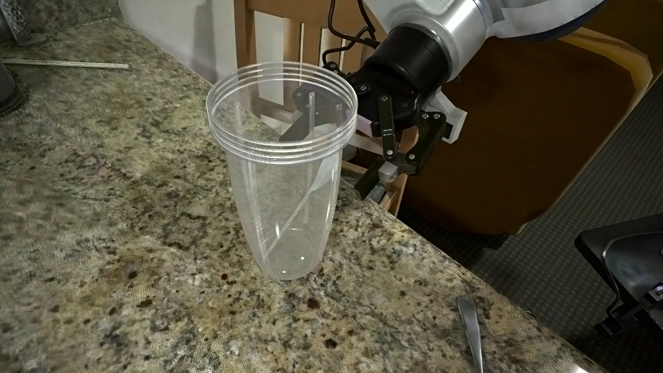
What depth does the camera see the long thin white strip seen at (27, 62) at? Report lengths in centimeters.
Approx. 62.9 cm
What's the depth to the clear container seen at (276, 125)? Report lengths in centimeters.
Approx. 34.0 cm
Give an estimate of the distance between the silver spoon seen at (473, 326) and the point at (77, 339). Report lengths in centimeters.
Approx. 34.5 cm
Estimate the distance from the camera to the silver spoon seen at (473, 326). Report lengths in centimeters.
Approx. 35.0 cm
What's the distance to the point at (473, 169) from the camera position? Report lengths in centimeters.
Approx. 137.3 cm
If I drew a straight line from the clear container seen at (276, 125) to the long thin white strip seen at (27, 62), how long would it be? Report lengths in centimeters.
Approx. 54.9 cm
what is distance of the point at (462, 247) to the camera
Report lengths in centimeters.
Approx. 163.6 cm
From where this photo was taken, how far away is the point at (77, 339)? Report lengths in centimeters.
Approx. 33.1 cm
